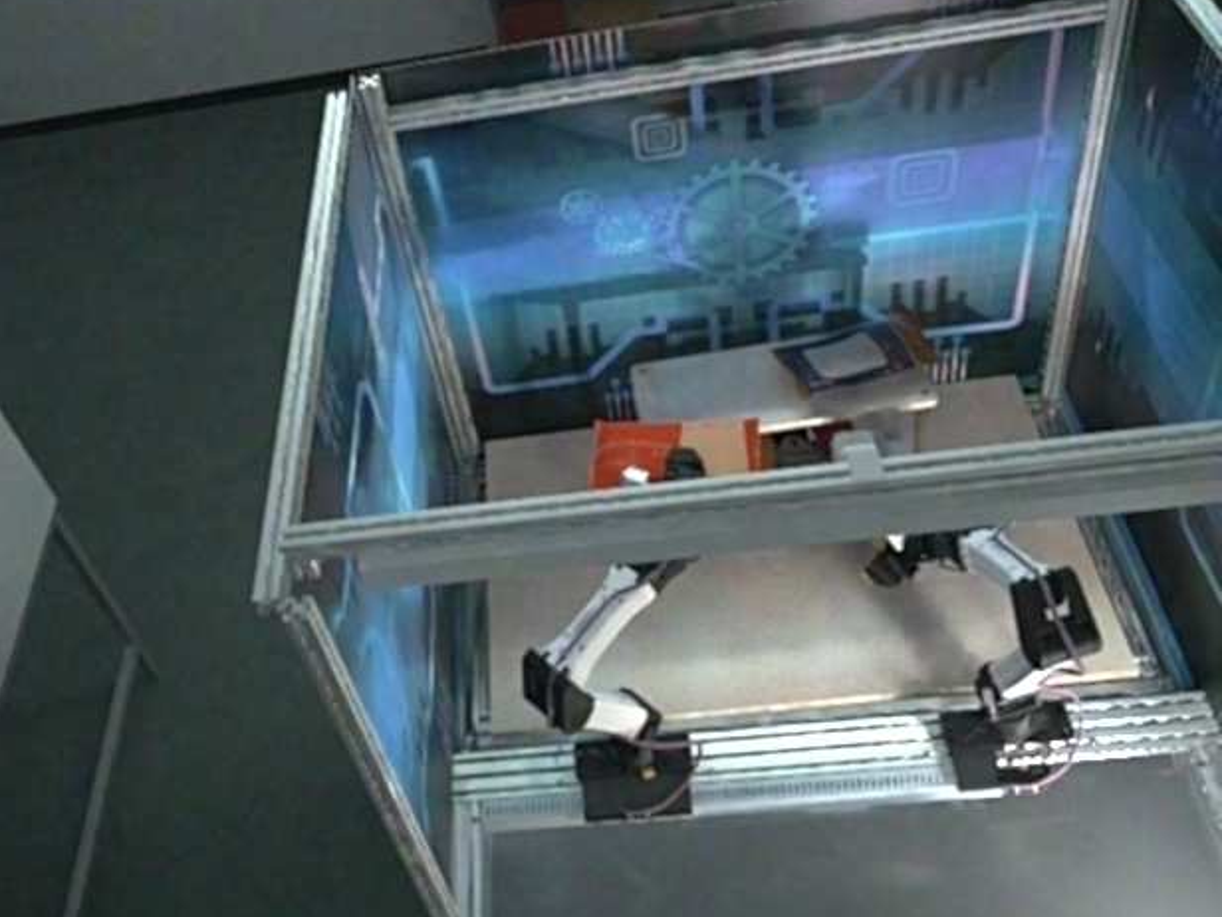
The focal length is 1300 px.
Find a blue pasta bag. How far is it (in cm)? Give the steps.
Location: (814, 374)
Endpoints: (793, 377), (922, 332)
Span in pixels = sqrt((922 - 793)^2 + (377 - 332)^2) = 137 px
Actual span: about 24.0 cm
Distance from the camera = focal length * actual span / span in pixels = 1300 * 24.0 / 137 = 227.7 cm
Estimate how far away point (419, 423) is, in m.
2.364
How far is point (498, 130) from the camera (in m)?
2.258
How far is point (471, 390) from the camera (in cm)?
270.7
